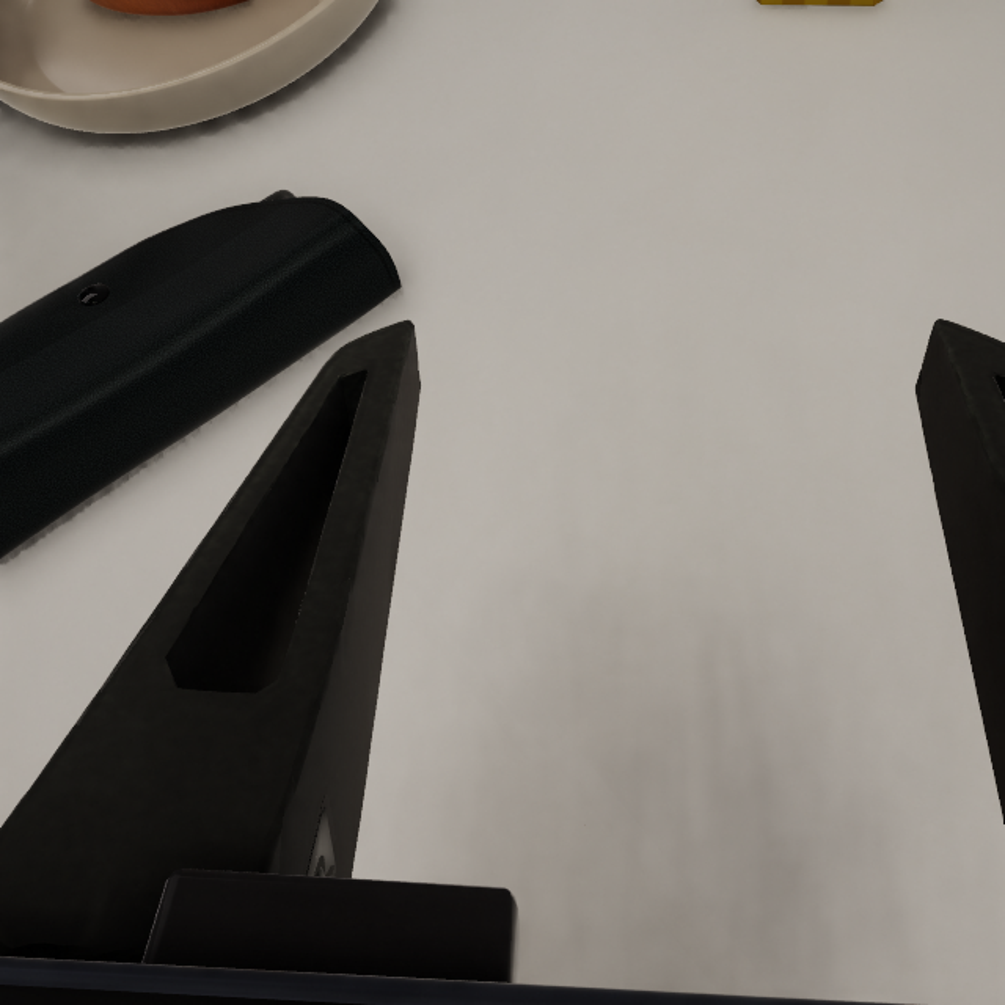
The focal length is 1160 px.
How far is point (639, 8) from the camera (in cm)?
45.9
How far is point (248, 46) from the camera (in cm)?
48.3
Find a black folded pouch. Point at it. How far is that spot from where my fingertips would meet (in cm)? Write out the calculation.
Where the fingertips would meet: pixel (668, 368), depth ≈ 12.1 cm
Black folded pouch: pixel (176, 310), depth ≈ 37.3 cm
Ahead = object depth − fingertip depth = 37.3 − 12.1 = 25.2 cm
Right of the fingertips ≈ -12.2 cm
Down from the fingertips ≈ -4.8 cm
Distance = √(ahead² + right² + down²) = √(25.2² + (-12.2)² + (-4.8)²) = 28.4 cm
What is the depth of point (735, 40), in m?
0.441
